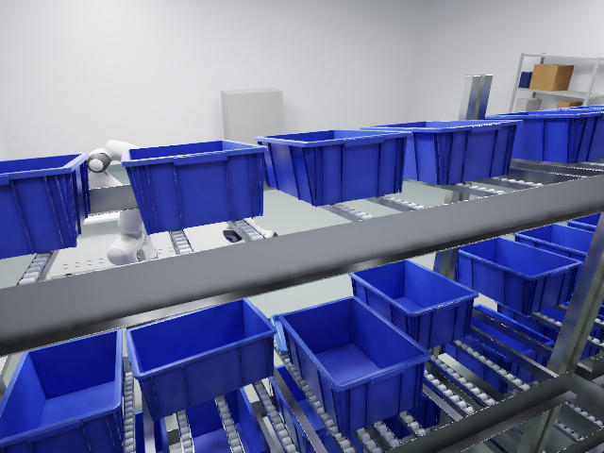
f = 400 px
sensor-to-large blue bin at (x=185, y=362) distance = 4.6 feet
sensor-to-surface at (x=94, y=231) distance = 10.4 feet
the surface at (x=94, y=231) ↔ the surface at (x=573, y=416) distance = 11.5 feet
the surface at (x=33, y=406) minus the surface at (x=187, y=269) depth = 2.6 feet
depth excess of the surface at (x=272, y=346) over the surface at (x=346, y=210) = 1.5 feet
